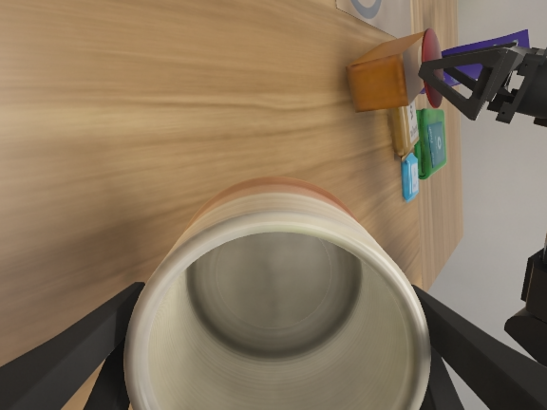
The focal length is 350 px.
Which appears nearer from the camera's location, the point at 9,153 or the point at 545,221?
the point at 9,153

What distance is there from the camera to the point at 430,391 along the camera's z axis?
0.303 feet

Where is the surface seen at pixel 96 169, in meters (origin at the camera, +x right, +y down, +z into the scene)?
(-0.116, -0.023, 0.228)

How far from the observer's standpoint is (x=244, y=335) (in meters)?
0.162

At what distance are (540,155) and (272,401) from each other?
1.211 meters

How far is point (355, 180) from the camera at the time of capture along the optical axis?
527 millimetres

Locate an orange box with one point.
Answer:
(397, 83)

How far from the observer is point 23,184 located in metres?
0.197

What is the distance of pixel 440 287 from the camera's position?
1306 millimetres

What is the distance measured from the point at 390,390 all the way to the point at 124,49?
25.4 centimetres

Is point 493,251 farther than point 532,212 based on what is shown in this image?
Yes

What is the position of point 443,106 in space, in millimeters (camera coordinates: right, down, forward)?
(443, -257, 921)

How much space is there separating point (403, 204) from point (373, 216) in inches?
5.72

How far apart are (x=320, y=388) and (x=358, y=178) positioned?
0.437 m

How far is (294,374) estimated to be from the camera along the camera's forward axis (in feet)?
0.464

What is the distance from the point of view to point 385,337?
0.358 ft

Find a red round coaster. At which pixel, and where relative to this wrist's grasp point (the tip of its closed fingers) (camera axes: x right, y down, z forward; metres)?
(433, 46), offset (0.187, -0.216, 0.301)

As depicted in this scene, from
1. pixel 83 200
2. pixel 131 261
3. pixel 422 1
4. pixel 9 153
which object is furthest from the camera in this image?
pixel 422 1

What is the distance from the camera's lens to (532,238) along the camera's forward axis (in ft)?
3.581
